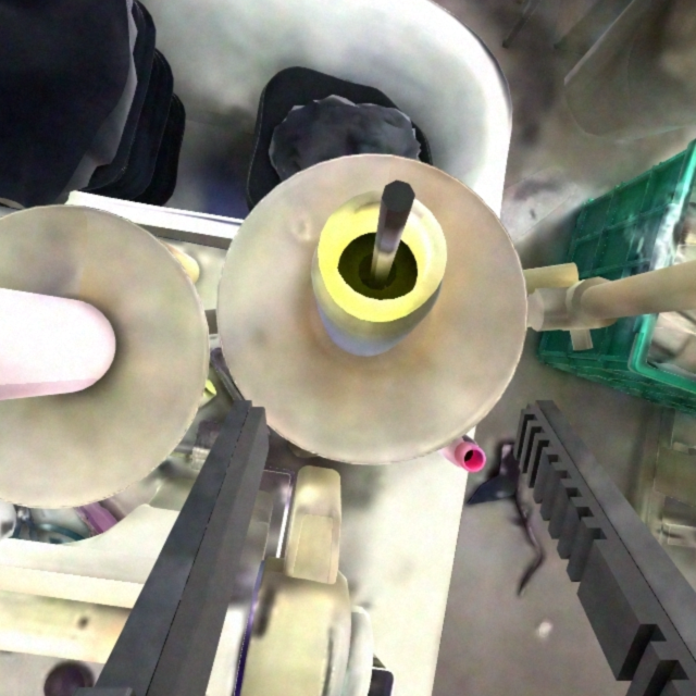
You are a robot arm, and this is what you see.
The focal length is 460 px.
Kindly provide the distance between the point at x=294, y=414 and the pink spool at x=81, y=340.
a. 90 millimeters
b. 54 millimeters
Answer: a
Check if the pink spool at x=81, y=340 is closer to camera than the point at x=248, y=53.
a. Yes
b. No
Answer: a
depth of the point at x=274, y=668
a. 535 millimeters
b. 315 millimeters
Answer: b
please estimate depth for the point at x=294, y=414
a. 102 millimeters
b. 51 millimeters
c. 26 millimeters
d. 204 millimeters
Answer: d
Guess how far the point at x=425, y=392 is from the lens.
a. 203 millimeters
b. 314 millimeters
c. 486 millimeters
Answer: a
the depth at the point at x=32, y=221?
a. 209 millimeters
b. 361 millimeters
c. 121 millimeters
Answer: a
In this picture, how far from the camera is the point at x=363, y=638?
a. 495 millimeters
b. 239 millimeters
c. 344 millimeters
Answer: c
